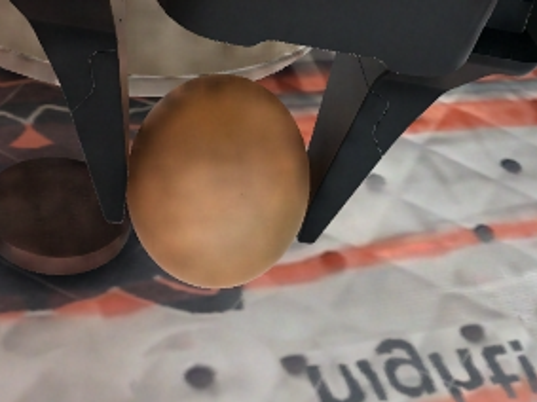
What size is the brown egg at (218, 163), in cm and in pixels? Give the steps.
Real size ≈ 5.1 cm
Edge pixels: (218, 74), (218, 287)
Apparent size = 287 − 74 = 213 px
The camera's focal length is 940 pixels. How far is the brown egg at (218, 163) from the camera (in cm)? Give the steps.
Depth = focal length × real size / apparent size = 940 × 5.1 / 213 = 22.5 cm
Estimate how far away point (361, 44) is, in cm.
13.0
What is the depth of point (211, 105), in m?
0.21
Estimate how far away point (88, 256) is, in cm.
28.9
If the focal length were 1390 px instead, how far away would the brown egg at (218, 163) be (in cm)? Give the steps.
Depth = focal length × real size / apparent size = 1390 × 5.1 / 213 = 33.3 cm
